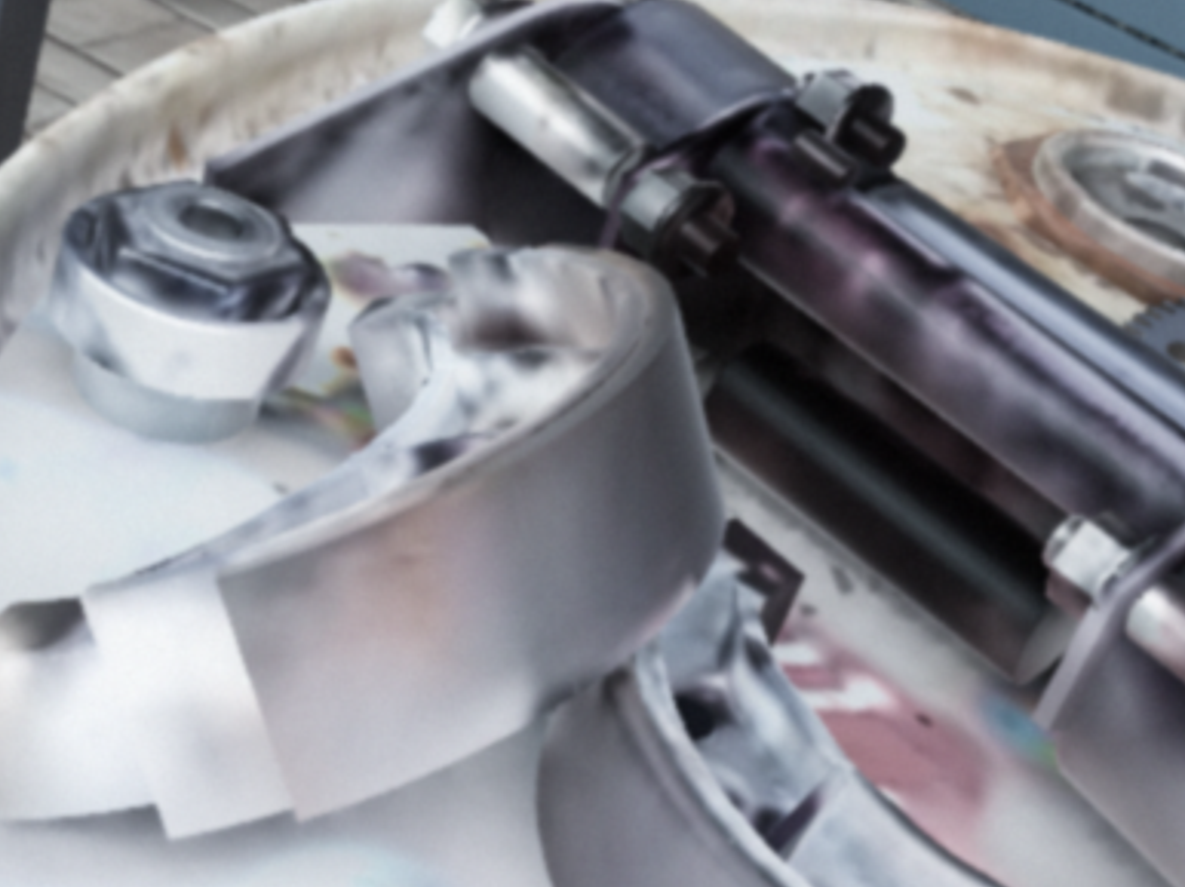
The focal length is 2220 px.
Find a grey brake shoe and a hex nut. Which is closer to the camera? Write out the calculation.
Grey brake shoe: pixel (293, 642), depth ≈ 22.5 cm
Hex nut: pixel (173, 262), depth ≈ 29.1 cm
Comparison: 22.5 < 29.1
Closer: grey brake shoe
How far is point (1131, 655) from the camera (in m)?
0.282
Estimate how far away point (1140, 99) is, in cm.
57.2
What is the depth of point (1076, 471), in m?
0.298
